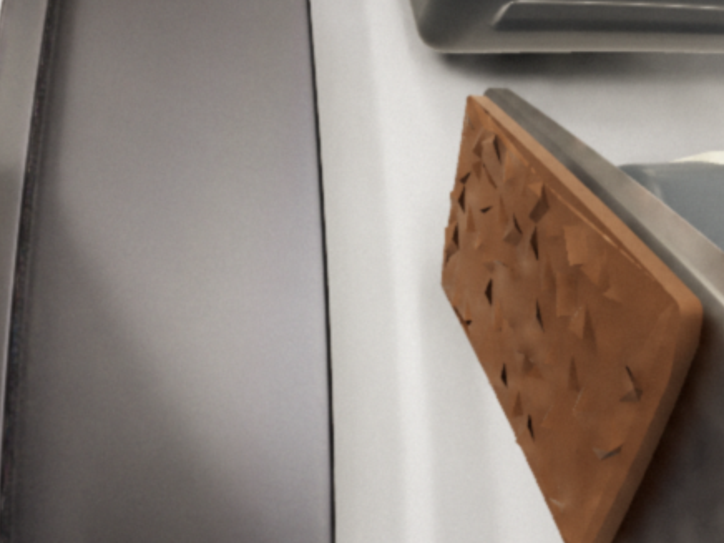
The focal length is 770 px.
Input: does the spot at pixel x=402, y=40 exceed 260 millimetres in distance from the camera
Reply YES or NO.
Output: NO.
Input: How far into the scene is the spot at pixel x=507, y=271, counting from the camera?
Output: 76 millimetres.
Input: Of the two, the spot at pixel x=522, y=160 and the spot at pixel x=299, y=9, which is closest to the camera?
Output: The spot at pixel x=522, y=160.
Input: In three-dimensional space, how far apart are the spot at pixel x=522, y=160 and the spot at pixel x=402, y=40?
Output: 59 millimetres.
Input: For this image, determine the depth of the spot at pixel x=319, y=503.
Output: 85 millimetres.
